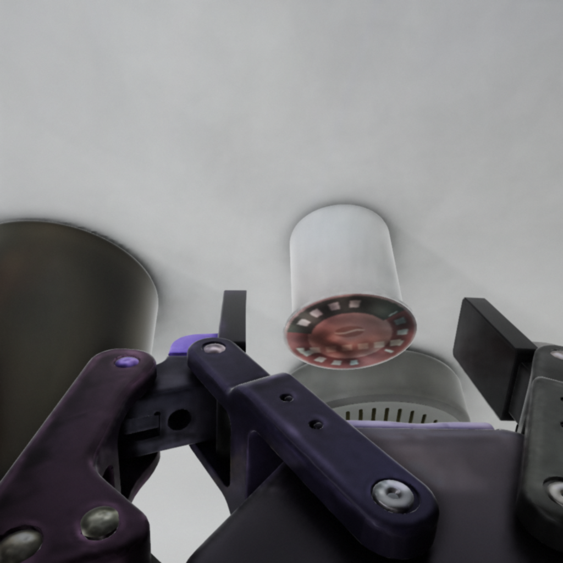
For this image, determine the depth of the small coffee pod at [341, 288].
A. 70 centimeters
B. 142 centimeters
C. 17 centimeters
D. 34 centimeters
C.
Looking at this photo, what's the depth of the spot at pixel [330, 280]?
A. 35 centimeters
B. 73 centimeters
C. 17 centimeters
C.
Which is closest to the camera between the spot at pixel [557, 406] and the spot at pixel [2, 352]?
A. the spot at pixel [2, 352]
B. the spot at pixel [557, 406]
B.
The spot at pixel [459, 193] is how far from the camera?
A. 19 centimeters
B. 9 centimeters
A.
Out of the spot at pixel [406, 166] and the spot at pixel [558, 334], which one is the farther away?
A. the spot at pixel [558, 334]
B. the spot at pixel [406, 166]
A.
Does the spot at pixel [19, 148] sit beyond the 7.9 centimeters mark from the camera?
A. No
B. Yes
B.
What's the distance between the spot at pixel [459, 193] and the small coffee pod at [341, 288]?
A. 13 centimeters
B. 9 centimeters
C. 4 centimeters
D. 6 centimeters
D.
